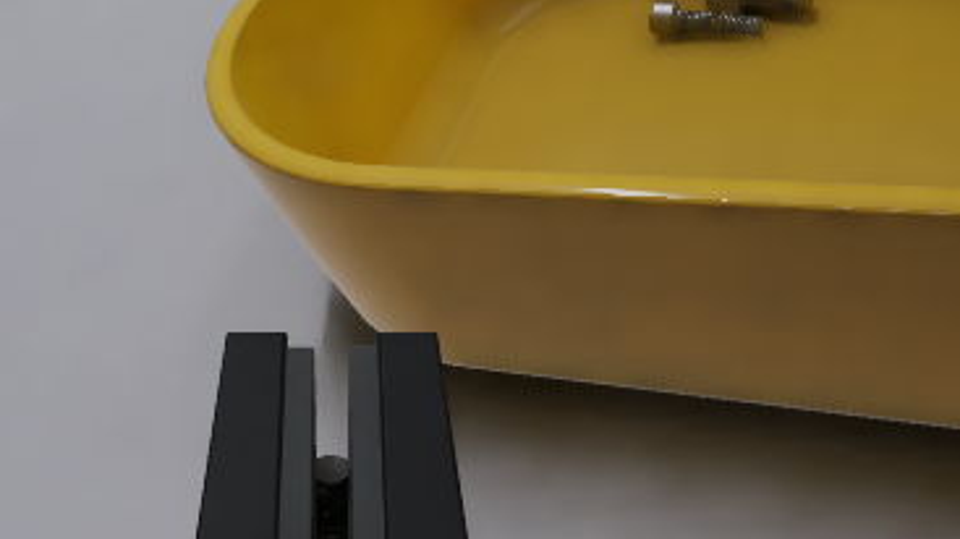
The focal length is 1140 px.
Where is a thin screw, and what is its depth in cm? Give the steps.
Location: (670, 11)
Opposite edges: (649, 18), (763, 18)
Size in the image = 763 - 649 = 114 px
True size ≈ 2.6 cm
Distance = focal length · true size / size in the image = 1140 · 2.6 / 114 = 26.0 cm
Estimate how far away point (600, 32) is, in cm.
29.5
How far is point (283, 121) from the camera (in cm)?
23.6
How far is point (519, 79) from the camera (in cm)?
29.0
